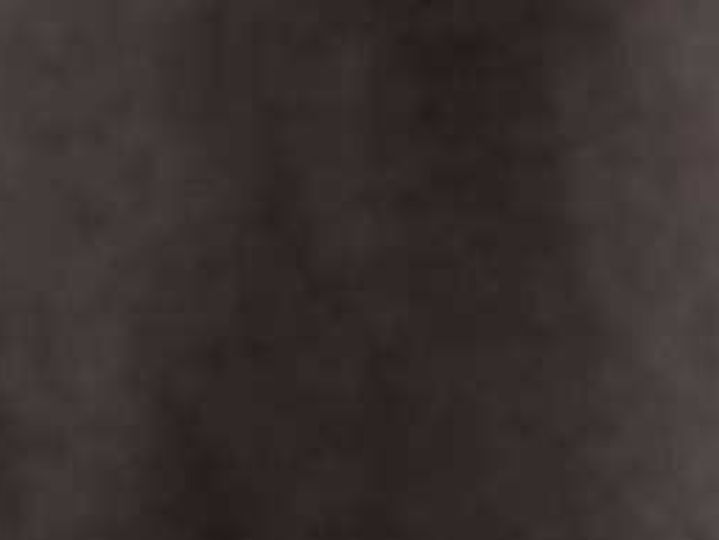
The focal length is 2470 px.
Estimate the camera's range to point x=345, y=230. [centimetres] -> 3.9 cm
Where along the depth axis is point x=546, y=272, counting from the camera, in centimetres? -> 3.9 cm
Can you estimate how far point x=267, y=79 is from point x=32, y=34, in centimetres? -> 0.4 cm
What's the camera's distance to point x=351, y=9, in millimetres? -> 39 mm
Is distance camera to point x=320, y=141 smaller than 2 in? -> Yes
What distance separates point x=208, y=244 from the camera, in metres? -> 0.040 m
